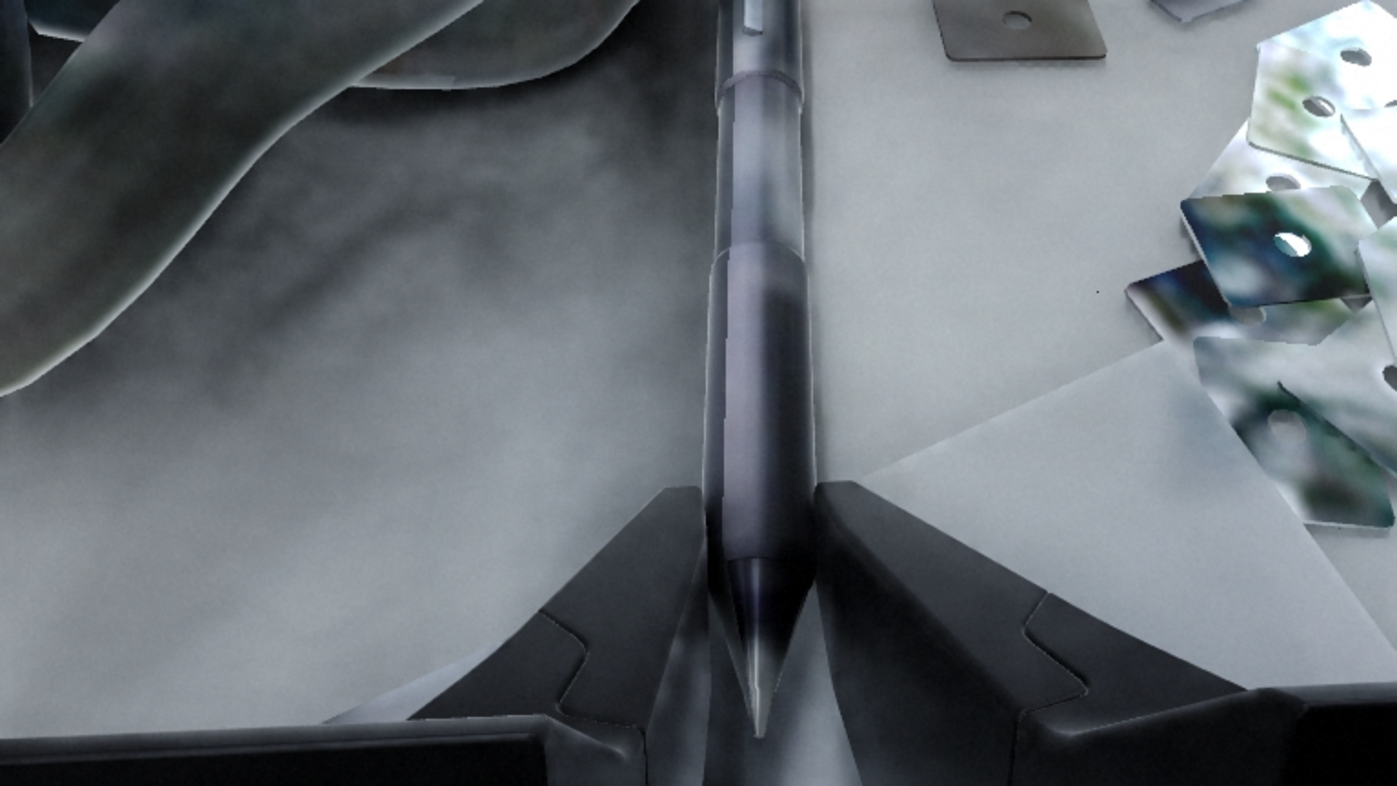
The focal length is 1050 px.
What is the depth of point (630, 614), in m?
0.08
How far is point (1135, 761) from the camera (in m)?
0.05
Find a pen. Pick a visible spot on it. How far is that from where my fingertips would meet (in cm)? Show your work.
Where the fingertips would meet: pixel (747, 531), depth ≈ 11.3 cm
Pen: pixel (761, 306), depth ≈ 12.3 cm
Ahead = object depth - fingertip depth = 12.3 - 11.3 = 1.0 cm
Right of the fingertips ≈ 0.2 cm
Down from the fingertips ≈ -2.5 cm
Distance = sqrt(ahead^2 + right^2 + down^2) = sqrt(1.0^2 + 0.2^2 + (-2.5)^2) = 2.7 cm
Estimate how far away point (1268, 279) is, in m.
0.15
